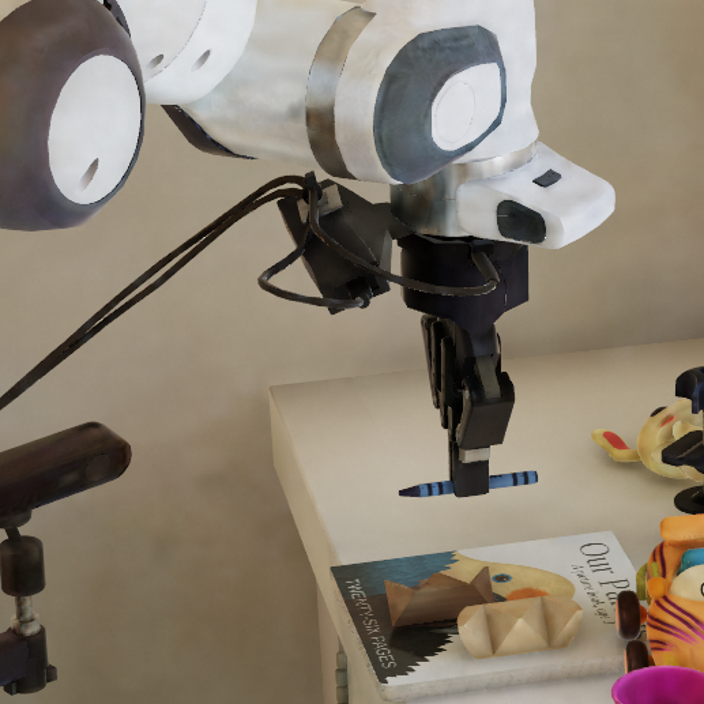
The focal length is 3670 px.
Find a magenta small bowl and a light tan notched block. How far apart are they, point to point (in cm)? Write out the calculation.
Magenta small bowl: at (682, 700), depth ≈ 207.4 cm
Light tan notched block: at (534, 632), depth ≈ 214.4 cm
Gap across the image ≈ 9.1 cm
Depth gap = 214.4 - 207.4 = 7.0 cm
Total distance = √(gap across the image² + depth gap²) = √(9.1² + 7.0²) = 11.5 cm
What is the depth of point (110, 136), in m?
1.644
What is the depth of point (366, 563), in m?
2.264
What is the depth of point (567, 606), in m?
2.150
